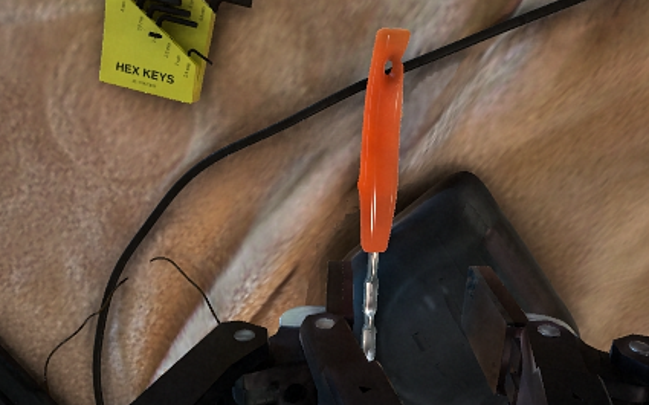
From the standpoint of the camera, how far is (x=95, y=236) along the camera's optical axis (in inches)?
11.64

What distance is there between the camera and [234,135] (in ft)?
0.914

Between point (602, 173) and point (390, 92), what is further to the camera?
point (602, 173)

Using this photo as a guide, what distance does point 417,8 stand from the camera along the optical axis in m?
0.259

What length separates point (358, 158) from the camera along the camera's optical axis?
263 mm

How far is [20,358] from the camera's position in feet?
1.048

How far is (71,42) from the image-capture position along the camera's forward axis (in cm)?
26.7

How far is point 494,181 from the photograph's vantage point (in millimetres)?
284

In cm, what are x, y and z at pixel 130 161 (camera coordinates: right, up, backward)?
(-10.5, 2.2, -28.4)

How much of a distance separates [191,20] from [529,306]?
221 millimetres

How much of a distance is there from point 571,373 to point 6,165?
0.294 m

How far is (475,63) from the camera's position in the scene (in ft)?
0.845

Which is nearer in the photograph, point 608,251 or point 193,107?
point 193,107

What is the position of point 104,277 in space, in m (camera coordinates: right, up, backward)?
(-0.129, -0.044, -0.304)

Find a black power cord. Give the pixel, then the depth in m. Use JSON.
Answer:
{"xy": [136, 243], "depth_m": 0.291}

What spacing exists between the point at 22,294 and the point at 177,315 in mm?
94

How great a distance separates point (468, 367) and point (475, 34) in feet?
0.536

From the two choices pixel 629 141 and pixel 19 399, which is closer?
pixel 629 141
